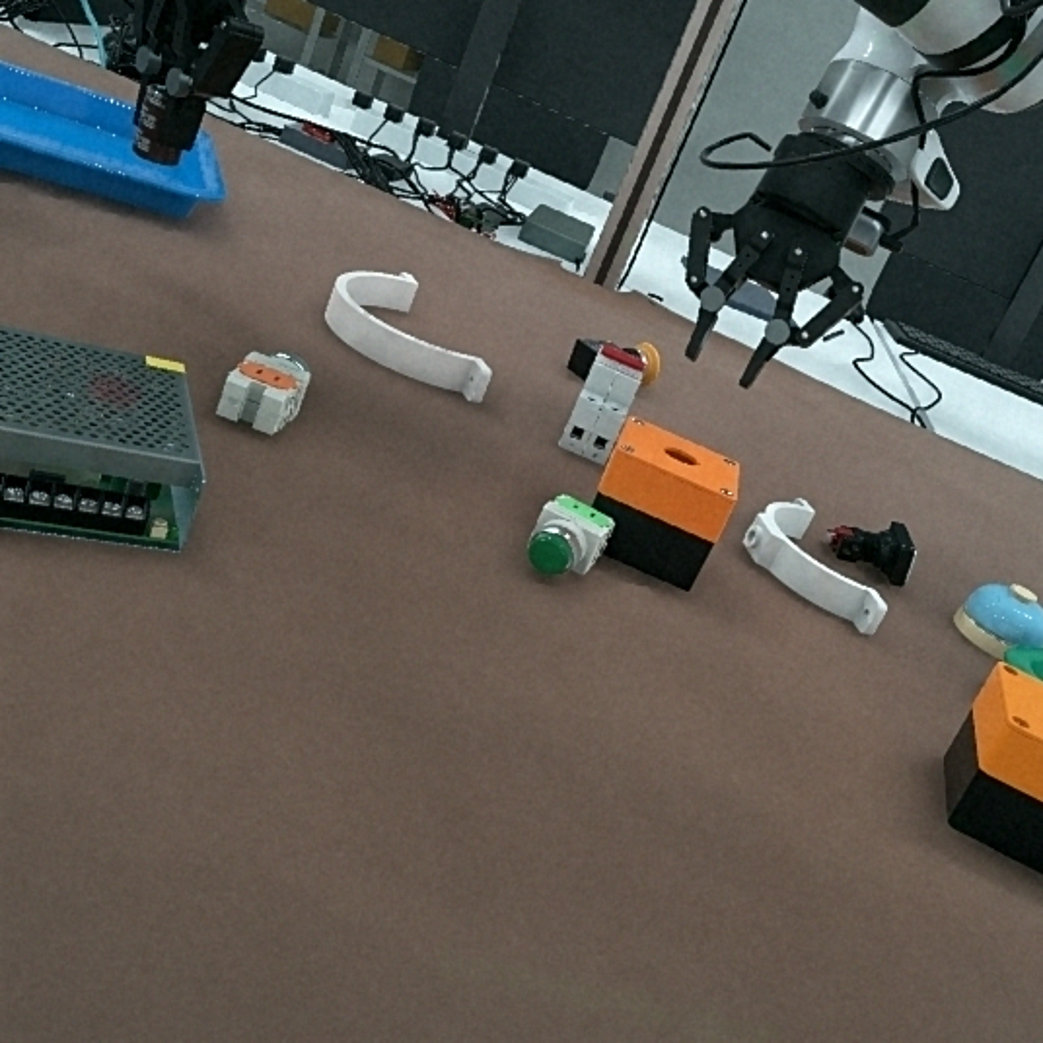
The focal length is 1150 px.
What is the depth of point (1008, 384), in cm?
195.8
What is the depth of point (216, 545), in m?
0.534
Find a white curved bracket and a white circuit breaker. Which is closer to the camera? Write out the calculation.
White curved bracket: at (849, 600), depth ≈ 75.1 cm
White circuit breaker: at (619, 372), depth ≈ 82.6 cm
Depths: 75.1 < 82.6
Closer to the camera: white curved bracket
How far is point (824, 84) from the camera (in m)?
0.810
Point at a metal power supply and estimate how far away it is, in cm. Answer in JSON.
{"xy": [61, 475], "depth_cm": 49.7}
